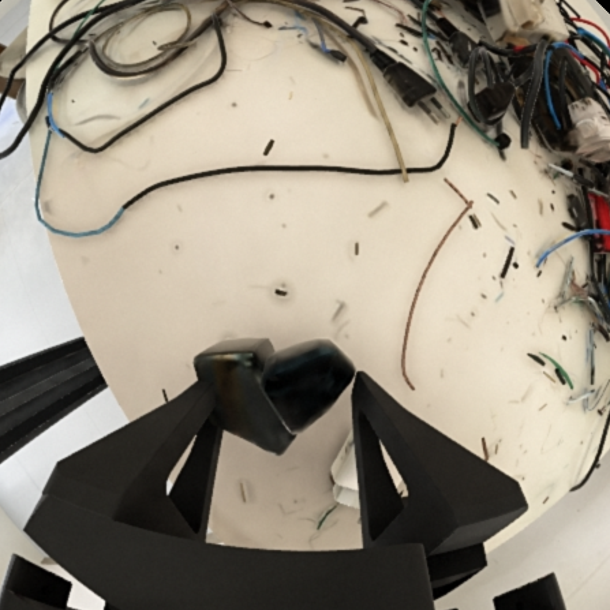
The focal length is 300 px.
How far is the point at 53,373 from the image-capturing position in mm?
317

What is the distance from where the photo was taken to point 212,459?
0.294ft

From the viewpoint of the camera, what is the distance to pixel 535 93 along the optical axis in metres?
0.101

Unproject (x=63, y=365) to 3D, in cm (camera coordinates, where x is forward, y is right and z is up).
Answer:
(34.4, -36.7, -8.8)

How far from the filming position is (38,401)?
0.266 m

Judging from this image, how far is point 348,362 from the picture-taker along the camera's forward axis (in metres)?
0.103

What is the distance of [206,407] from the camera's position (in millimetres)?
84

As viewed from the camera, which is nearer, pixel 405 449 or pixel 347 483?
pixel 405 449

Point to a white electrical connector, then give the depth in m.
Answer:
(579,141), 0.130 m

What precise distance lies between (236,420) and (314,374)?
34 millimetres

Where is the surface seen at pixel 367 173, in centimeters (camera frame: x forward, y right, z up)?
(15.4, 3.5, 7.3)

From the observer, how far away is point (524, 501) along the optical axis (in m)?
0.038

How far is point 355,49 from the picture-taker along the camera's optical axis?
0.145 meters

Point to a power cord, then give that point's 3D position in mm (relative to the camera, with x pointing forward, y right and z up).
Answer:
[397, 73], at (138, 57, 141)

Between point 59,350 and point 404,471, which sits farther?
point 59,350

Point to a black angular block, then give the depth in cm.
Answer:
(266, 390), 8.6 cm

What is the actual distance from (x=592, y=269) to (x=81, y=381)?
644mm

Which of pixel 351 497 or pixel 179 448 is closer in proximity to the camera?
pixel 179 448

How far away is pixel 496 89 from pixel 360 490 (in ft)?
0.762

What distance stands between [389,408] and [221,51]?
216 mm
